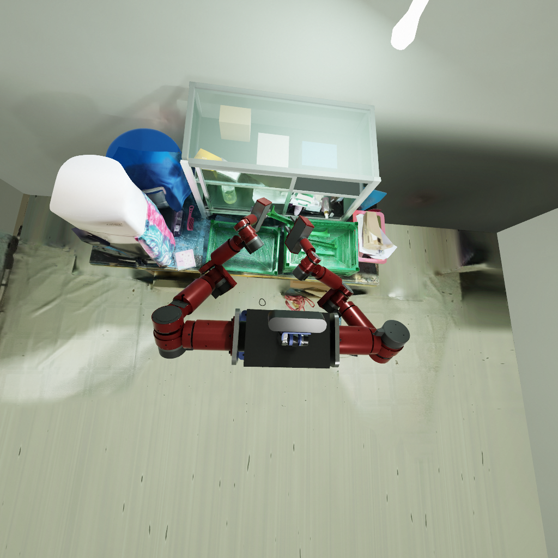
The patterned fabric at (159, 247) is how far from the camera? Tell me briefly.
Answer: That's 1235 millimetres.
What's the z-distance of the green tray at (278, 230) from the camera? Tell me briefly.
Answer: I'd estimate 1544 millimetres.
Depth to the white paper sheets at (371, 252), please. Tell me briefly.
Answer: Approximately 1507 millimetres.
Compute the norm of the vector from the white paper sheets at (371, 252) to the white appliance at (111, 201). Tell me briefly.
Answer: About 1290 millimetres.
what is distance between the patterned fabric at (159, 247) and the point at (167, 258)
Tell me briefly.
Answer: Around 167 millimetres.
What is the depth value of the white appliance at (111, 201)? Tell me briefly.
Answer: Roughly 908 millimetres from the viewpoint.
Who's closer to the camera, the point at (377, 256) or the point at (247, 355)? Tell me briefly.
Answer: The point at (247, 355) is closest.
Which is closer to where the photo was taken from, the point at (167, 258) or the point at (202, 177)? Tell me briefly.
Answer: Pretty sure it's the point at (202, 177).
